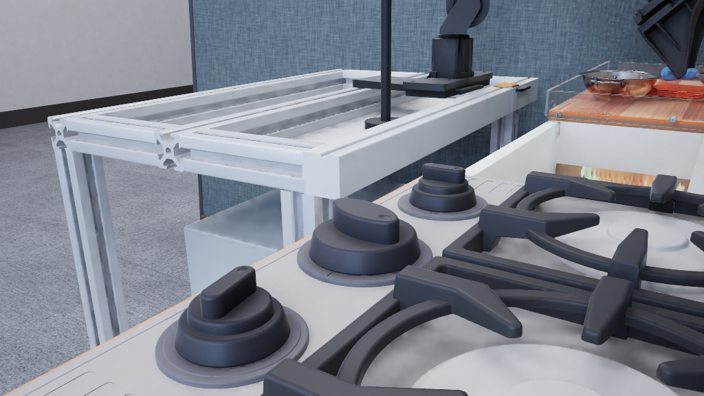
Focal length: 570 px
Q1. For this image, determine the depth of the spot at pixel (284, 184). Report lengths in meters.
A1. 0.527

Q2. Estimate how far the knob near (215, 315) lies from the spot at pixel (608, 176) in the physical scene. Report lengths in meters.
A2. 0.588

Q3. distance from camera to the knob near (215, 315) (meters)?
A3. 0.169

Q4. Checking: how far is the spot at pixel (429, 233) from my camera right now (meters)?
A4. 0.272

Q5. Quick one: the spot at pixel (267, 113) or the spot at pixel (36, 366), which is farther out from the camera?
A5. spot at pixel (36, 366)

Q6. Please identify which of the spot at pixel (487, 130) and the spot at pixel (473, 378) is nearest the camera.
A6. spot at pixel (473, 378)

